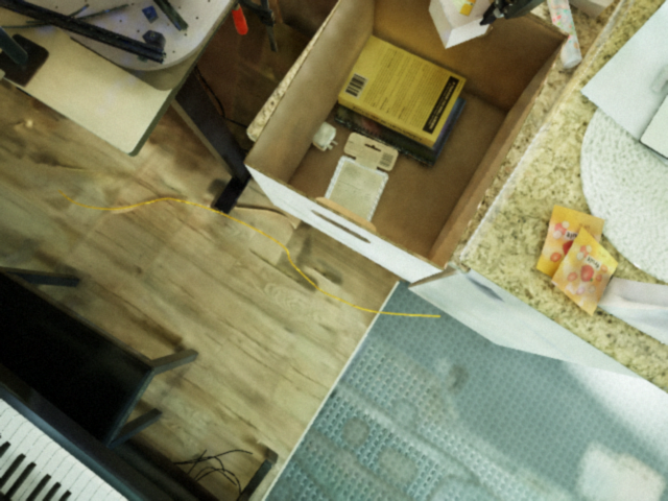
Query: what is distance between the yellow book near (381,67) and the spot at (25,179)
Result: ~157.6 cm
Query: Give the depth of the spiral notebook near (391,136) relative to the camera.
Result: Estimated at 89.3 cm.
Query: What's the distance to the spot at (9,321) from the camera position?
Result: It's 127.0 cm away.
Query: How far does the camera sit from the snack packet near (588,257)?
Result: The depth is 72.5 cm.
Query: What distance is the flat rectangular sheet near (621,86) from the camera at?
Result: 78.4 cm.
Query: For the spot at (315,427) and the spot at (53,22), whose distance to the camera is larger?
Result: The spot at (315,427) is the more distant one.
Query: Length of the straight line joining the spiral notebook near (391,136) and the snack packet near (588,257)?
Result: roughly 40.6 cm
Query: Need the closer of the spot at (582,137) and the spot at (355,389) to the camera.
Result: That would be the spot at (582,137).
